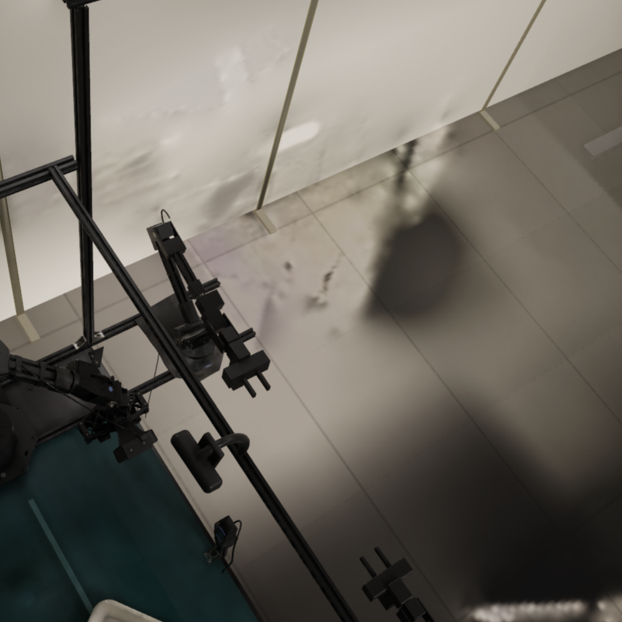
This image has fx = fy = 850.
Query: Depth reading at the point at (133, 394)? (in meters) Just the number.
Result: 1.82
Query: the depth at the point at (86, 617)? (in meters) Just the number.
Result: 1.74
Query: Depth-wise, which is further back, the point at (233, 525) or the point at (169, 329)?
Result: point at (169, 329)
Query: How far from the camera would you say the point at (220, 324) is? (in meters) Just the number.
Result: 1.84
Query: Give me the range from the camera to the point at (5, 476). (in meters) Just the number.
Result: 1.81
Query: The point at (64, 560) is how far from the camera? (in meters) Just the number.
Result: 1.79
